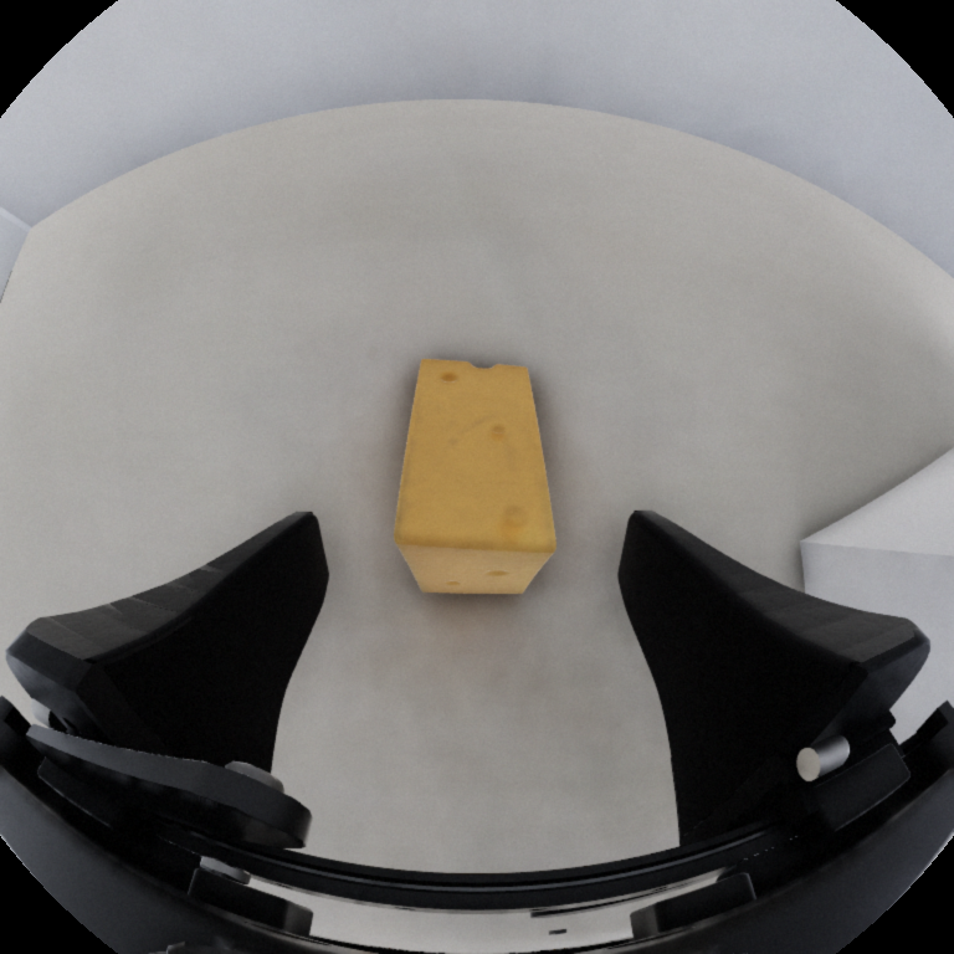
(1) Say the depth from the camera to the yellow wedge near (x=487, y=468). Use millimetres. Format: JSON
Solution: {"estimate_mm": 95}
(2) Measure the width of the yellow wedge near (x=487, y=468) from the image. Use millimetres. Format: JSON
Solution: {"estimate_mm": 33}
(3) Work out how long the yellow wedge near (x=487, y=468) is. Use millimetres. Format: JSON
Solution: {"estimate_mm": 68}
